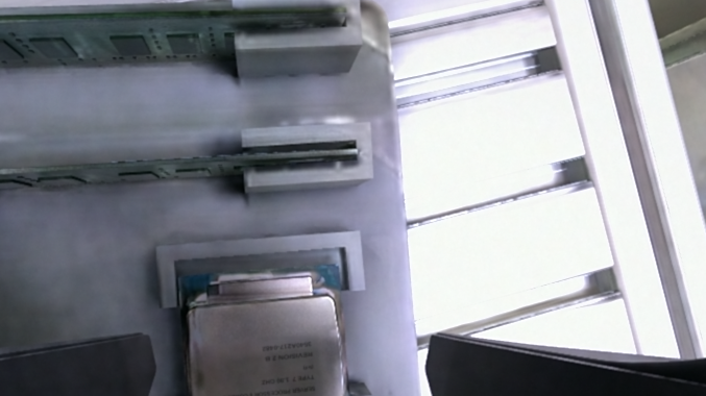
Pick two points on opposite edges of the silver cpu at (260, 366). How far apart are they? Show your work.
Physical span ≈ 4.4 cm
Opposite edges: (184, 373), (346, 360)
Span in pixels = sqrt((346 - 184)^2 + (373 - 360)^2) = 163 px
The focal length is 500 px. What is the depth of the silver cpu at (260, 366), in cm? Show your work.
Depth = focal length * physical span / span in pixels = 500 * 4.4 / 163 = 13.5 cm
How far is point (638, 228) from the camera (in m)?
0.171
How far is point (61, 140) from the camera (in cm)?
14.7
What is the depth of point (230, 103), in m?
0.153
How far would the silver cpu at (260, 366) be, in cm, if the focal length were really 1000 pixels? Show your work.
Depth = focal length * physical span / span in pixels = 1000 * 4.4 / 163 = 27.0 cm
